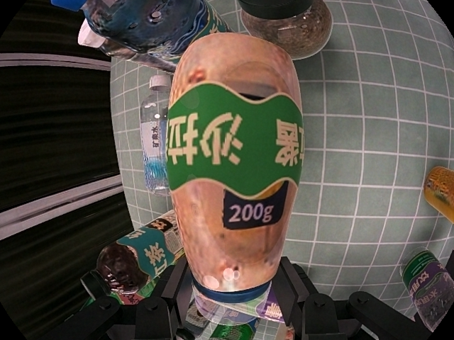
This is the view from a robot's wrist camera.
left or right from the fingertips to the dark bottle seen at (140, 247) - left
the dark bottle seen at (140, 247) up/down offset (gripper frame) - down: 1.1 inches
